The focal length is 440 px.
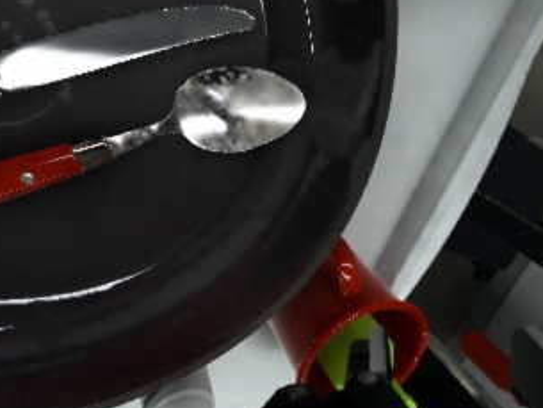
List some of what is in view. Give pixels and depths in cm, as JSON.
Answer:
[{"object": "red handled utensil", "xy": [266, 114], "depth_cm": 23.5}]

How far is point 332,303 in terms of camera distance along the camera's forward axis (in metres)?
0.252

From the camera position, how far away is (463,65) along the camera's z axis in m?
0.281

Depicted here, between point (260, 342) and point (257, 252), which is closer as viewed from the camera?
point (257, 252)

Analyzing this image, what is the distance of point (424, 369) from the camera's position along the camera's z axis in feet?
4.500

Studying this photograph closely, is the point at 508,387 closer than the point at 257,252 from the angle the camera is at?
No

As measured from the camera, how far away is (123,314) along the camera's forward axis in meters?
0.262

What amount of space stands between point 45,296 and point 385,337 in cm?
19.1

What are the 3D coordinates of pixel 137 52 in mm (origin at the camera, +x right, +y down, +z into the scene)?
(-54, -64, 216)

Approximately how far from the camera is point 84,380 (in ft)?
0.784

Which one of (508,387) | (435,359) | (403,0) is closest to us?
(403,0)

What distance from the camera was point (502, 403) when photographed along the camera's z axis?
1.431 metres

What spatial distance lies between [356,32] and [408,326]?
180 mm

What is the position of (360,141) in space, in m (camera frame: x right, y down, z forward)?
(0.047, -0.031, 0.223)

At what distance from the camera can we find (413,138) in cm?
29.3

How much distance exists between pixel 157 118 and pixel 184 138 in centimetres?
1.5

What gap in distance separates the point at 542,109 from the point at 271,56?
1.396 meters

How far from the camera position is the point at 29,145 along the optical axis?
22.3 cm
